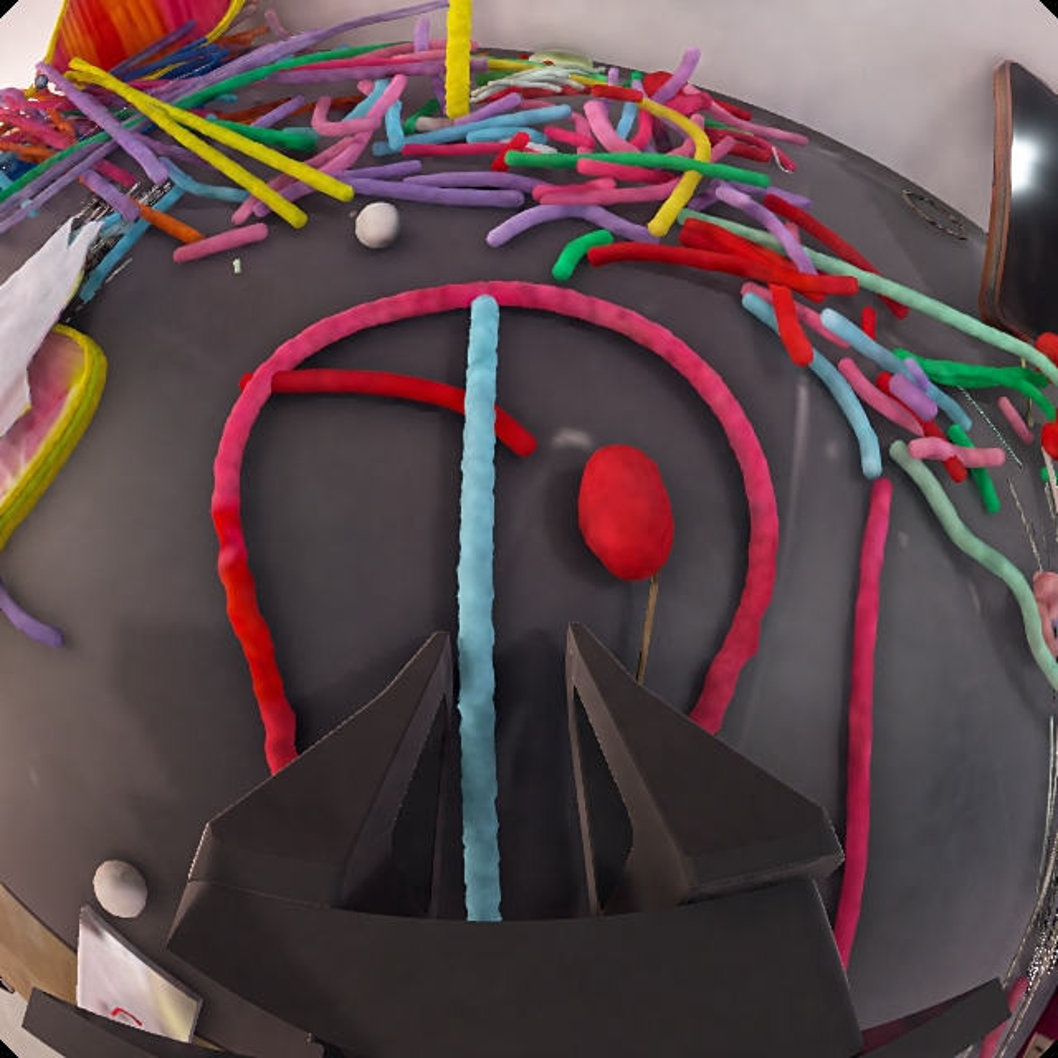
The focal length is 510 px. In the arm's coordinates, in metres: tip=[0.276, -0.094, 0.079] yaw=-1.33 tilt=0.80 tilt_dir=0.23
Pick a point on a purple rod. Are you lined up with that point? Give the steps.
Purple rod: at (435, 179)
Going straight down, the gripper lands at: (508, 649)
Gap right in the image: about -0.028 m
Gap up in the image: about 0.171 m
Image right, in the arm's axes = (cos(yaw), sin(yaw)) = (cos(-1.33), sin(-1.33)) = (0.238, -0.971)
Image up, in the arm's axes = (-sin(yaw), cos(yaw)) = (0.971, 0.238)
Move = gap right * image right + gap up * image up = -0.028 * (0.238, -0.971) + 0.171 * (0.971, 0.238) = (0.159, 0.068) m
Goal = tip + move = (0.276, -0.094) + (0.159, 0.068) = (0.435, -0.026) m
Length of the move = sqrt(0.159^2 + 0.068^2) = 0.173 m
Lined up (within 0.02 m)? 0.173 >= 0.02, so no
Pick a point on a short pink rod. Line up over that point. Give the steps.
Short pink rod: at (220, 240)
Going straight down, the gripper lands at: (508, 649)
Gap right in the image: about -0.116 m
Gap up in the image: about 0.150 m
Image right, in the arm's axes = (cos(yaw), sin(yaw)) = (cos(-1.33), sin(-1.33)) = (0.238, -0.971)
Image up, in the arm's axes = (-sin(yaw), cos(yaw)) = (0.971, 0.238)
Move = gap right * image right + gap up * image up = -0.116 * (0.238, -0.971) + 0.150 * (0.971, 0.238) = (0.118, 0.148) m
Goal = tip + move = (0.276, -0.094) + (0.118, 0.148) = (0.394, 0.054) m
Length of the move = sqrt(0.118^2 + 0.148^2) = 0.189 m
Lined up before the move (within 0.02 m)? 0.189 >= 0.02, so no
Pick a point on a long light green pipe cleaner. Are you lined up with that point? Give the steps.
Long light green pipe cleaner: at (1019, 349)
Going straight down, the gripper lands at: (508, 649)
Gap right in the image: about 0.210 m
Gap up in the image: about 0.099 m
Image right, in the arm's axes = (cos(yaw), sin(yaw)) = (cos(-1.33), sin(-1.33)) = (0.238, -0.971)
Image up, in the arm's axes = (-sin(yaw), cos(yaw)) = (0.971, 0.238)
Move = gap right * image right + gap up * image up = 0.210 * (0.238, -0.971) + 0.099 * (0.971, 0.238) = (0.146, -0.180) m
Goal = tip + move = (0.276, -0.094) + (0.146, -0.180) = (0.422, -0.274) m
Length of the move = sqrt(0.146^2 + (-0.180)^2) = 0.232 m
Lined up (within 0.02 m)? 0.232 >= 0.02, so no
